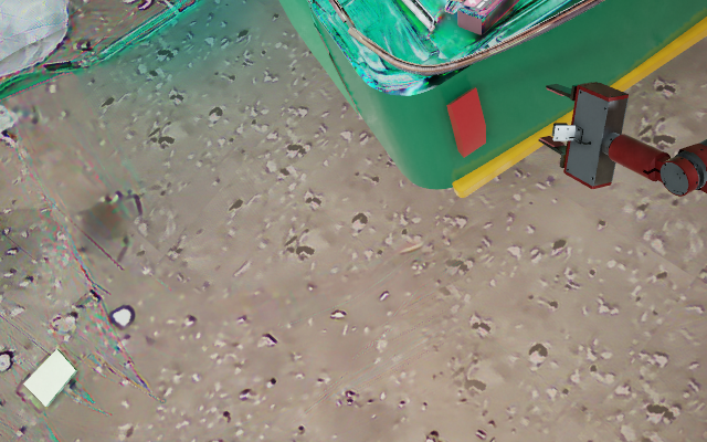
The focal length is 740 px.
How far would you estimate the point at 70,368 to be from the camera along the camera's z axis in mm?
2594

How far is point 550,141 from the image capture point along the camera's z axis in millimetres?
1325

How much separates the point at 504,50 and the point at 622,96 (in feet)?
1.609

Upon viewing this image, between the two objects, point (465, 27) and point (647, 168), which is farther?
point (465, 27)

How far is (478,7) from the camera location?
157.1 cm

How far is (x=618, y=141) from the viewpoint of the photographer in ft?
3.816

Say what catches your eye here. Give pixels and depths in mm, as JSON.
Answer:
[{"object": "small white rectangle", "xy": [70, 369], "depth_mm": 2593}]

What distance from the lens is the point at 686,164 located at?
106.7 cm

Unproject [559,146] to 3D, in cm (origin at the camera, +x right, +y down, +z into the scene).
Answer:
(36.8, -13.3, 131.5)

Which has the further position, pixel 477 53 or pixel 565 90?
pixel 477 53

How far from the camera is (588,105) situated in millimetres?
1200

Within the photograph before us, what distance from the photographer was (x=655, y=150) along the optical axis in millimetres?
1116

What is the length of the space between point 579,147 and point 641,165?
137 mm

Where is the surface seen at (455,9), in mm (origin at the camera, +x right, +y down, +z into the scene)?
(223, -462, 1608)

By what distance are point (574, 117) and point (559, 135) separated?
0.038 meters

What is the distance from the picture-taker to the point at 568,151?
4.151ft

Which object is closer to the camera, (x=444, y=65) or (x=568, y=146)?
(x=568, y=146)

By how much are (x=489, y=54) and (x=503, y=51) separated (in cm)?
5.6
